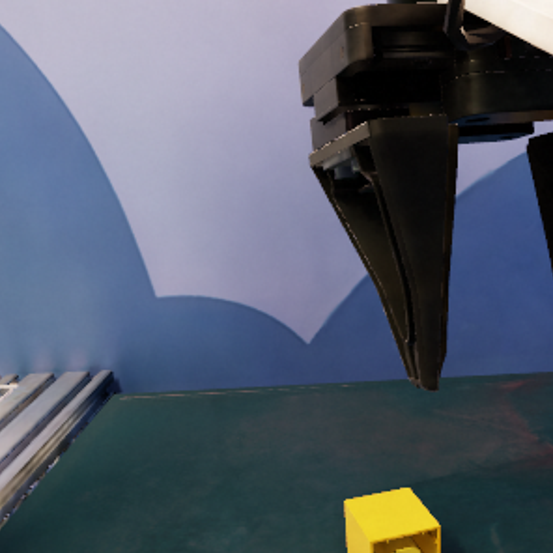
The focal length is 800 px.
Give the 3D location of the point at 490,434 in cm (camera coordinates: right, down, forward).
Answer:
(13.5, 10.0, 49.0)

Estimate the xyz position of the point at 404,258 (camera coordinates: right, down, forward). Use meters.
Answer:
(0.034, -0.005, 0.212)

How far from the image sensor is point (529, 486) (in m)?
0.418

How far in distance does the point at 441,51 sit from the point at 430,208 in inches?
1.58

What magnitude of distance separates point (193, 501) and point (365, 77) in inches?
10.96

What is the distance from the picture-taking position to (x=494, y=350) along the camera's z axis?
25.77 inches

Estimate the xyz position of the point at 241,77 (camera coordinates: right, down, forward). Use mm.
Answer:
(-24, -151, 631)

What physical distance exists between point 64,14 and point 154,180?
5.31 inches

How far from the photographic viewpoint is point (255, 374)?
0.684m

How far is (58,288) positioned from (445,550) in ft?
1.394

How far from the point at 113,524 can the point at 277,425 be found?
0.142 meters

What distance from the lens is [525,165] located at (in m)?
0.620

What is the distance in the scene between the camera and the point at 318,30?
2.023 ft

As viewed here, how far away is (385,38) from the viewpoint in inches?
7.96

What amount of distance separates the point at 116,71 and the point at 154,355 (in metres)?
0.227

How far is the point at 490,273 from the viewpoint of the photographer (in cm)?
64.1

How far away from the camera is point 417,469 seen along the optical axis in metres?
0.452

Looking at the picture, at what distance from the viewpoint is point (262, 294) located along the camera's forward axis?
2.190ft
